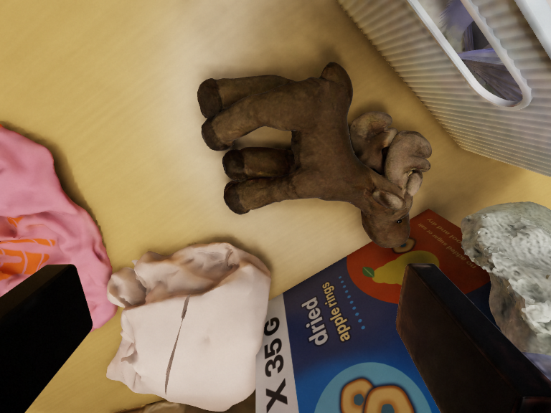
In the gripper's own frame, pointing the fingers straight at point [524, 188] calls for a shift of 28.6 cm to the right and 4.2 cm down.
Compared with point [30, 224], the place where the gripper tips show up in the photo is lower.
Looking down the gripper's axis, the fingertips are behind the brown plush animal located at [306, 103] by 15.0 cm.
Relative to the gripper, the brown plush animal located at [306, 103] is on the right.
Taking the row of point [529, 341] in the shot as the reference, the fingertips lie above it.
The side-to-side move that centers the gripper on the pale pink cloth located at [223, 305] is 4.1 cm to the left.
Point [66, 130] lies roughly 26.5 cm from the fingertips.
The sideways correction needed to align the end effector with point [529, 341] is 13.6 cm to the right.
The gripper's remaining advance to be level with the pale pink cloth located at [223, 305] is 14.5 cm.
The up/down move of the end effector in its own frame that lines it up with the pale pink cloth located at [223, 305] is 13.5 cm down.
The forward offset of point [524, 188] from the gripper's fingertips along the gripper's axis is 22.4 cm.
